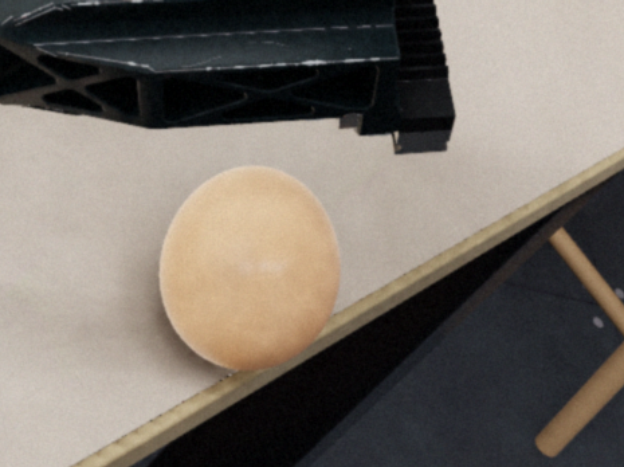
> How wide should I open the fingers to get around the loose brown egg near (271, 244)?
3.9 centimeters
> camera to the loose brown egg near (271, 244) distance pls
34.2 centimeters
